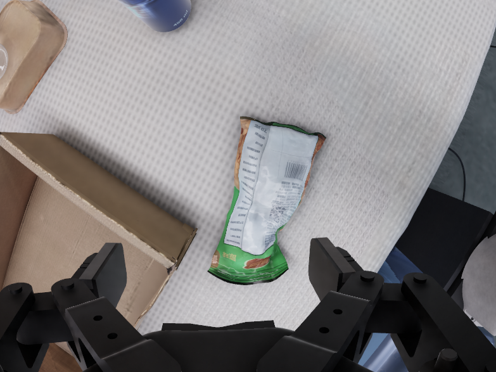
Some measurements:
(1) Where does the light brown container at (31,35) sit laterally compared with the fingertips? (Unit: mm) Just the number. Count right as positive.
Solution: -252
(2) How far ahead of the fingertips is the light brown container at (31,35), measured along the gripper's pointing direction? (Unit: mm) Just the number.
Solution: 267
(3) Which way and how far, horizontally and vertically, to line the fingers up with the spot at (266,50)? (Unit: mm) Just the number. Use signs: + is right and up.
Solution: (64, 140)
